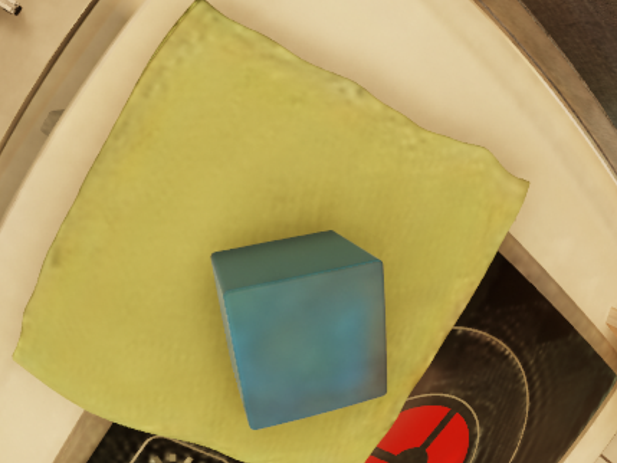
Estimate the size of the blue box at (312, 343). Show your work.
Real size ≈ 3.9 cm
Endpoints: (292, 237), (326, 412)
Apparent size = √((326 - 292)² + (412 - 237)²) = 178 px
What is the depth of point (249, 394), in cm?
8.5
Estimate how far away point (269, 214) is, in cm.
10.6
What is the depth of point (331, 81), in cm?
10.3
